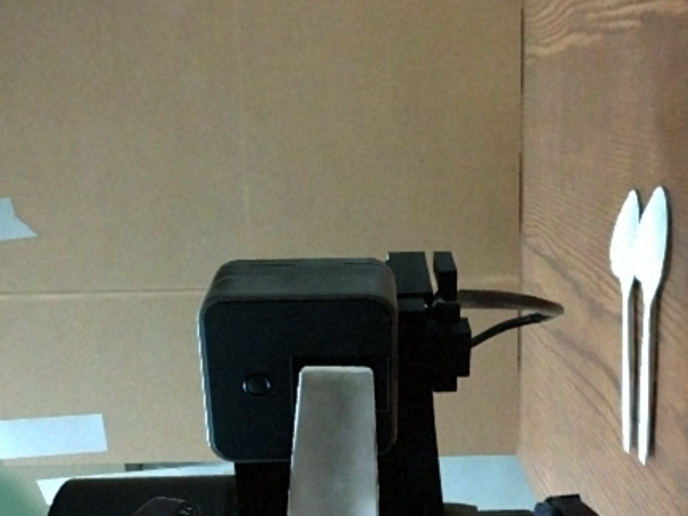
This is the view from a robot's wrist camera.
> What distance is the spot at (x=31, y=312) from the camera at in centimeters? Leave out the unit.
92.9
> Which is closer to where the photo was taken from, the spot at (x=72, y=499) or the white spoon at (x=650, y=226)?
spot at (x=72, y=499)
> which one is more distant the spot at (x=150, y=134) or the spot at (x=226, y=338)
spot at (x=150, y=134)
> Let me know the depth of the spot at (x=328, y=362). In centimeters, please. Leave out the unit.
19.9
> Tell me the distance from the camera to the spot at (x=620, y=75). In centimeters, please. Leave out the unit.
54.0
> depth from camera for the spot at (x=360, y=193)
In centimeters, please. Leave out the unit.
89.4
